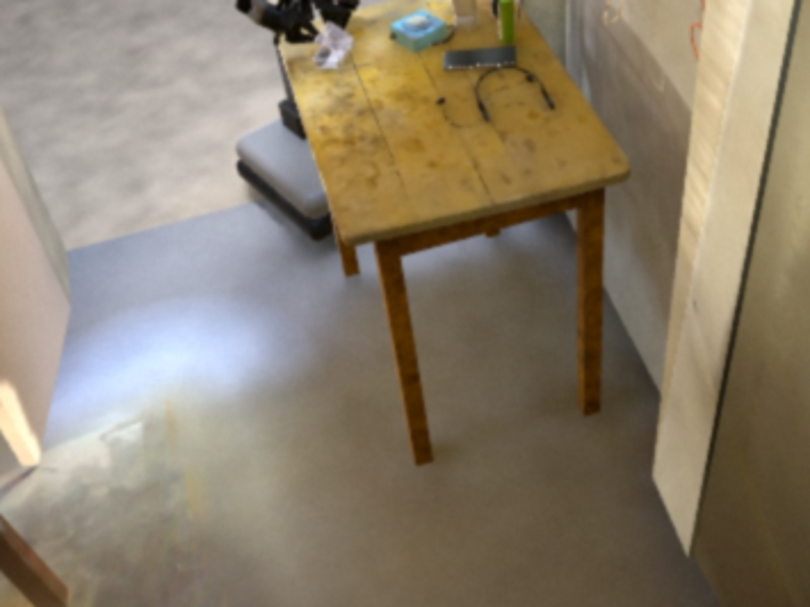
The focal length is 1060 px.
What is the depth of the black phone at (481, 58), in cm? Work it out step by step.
True span: about 16.8 cm
Endpoints: (443, 62), (517, 55)
Span in the image = sqrt((517 - 443)^2 + (62 - 55)^2) = 74 px
Distance from the camera = focal length * true span / span in the image = 1060 * 16.8 / 74 = 240.6 cm
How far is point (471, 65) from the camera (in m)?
2.37
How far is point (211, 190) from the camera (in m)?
3.48
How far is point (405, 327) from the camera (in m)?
2.24
